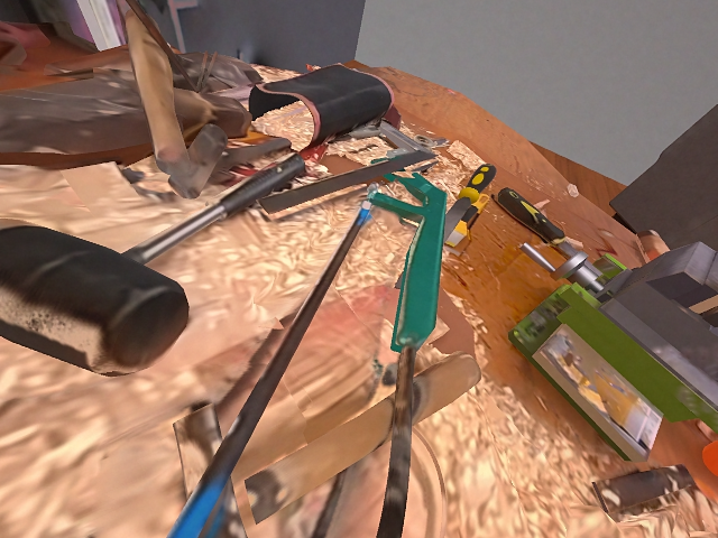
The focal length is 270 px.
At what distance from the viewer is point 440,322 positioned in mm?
239

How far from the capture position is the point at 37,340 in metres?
0.131

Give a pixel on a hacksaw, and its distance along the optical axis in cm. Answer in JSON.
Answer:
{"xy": [422, 266], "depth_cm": 25.7}

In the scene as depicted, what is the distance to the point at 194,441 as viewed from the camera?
0.449 ft

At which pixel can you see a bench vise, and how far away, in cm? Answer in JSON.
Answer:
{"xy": [625, 382], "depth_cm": 22.1}

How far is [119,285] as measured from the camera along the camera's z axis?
0.139m

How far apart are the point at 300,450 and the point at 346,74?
497mm

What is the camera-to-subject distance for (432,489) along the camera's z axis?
6.20 inches

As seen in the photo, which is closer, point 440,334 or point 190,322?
point 190,322

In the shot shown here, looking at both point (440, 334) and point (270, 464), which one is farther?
point (440, 334)

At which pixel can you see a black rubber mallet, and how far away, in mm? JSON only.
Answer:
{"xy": [97, 298], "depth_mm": 132}

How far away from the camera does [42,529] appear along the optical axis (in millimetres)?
126

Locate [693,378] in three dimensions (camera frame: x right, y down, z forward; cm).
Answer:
(23.7, 7.7, 19.3)

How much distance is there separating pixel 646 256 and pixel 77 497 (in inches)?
25.35

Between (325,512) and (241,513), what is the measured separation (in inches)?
1.61

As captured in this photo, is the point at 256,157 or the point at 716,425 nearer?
the point at 716,425

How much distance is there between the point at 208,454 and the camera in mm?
136

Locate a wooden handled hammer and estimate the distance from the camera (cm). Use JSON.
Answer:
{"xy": [194, 166], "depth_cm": 24.6}

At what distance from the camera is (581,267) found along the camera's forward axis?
0.848 ft

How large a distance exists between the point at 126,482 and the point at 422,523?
0.503 ft

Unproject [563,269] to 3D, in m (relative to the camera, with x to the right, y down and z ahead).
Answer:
(0.194, 0.001, 0.259)
